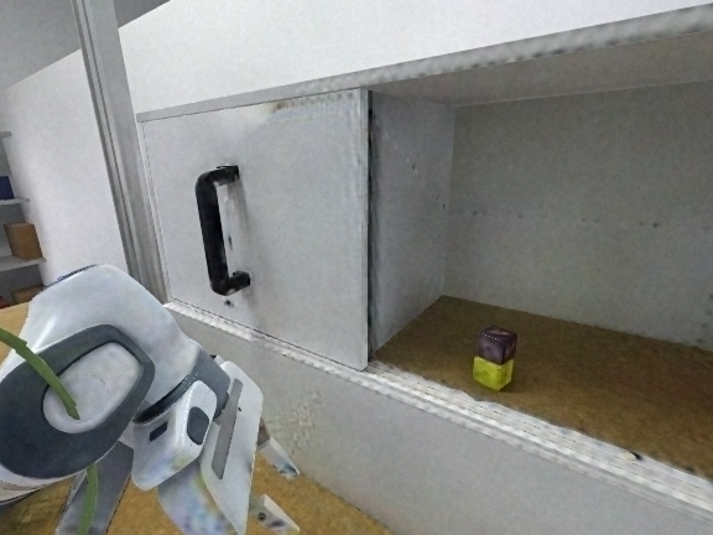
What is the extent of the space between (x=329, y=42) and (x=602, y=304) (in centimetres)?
75.2

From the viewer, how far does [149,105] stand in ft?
4.130

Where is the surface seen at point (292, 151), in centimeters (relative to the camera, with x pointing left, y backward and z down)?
(8.9, -49.1, -15.7)

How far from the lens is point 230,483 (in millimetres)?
322

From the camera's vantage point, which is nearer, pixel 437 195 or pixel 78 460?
pixel 78 460

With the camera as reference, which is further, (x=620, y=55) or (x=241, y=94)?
(x=241, y=94)

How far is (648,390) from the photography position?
50.0 cm

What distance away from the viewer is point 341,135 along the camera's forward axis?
444 millimetres

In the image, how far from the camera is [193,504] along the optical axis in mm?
287

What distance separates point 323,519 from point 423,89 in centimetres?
62.8

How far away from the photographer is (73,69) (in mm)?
1493

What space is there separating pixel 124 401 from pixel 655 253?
0.710m

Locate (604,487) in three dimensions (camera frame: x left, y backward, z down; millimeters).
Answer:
(-233, -378, 209)

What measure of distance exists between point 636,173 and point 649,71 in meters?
0.203

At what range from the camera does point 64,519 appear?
0.283 m

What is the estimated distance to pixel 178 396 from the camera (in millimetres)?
318

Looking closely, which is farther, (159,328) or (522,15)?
(522,15)
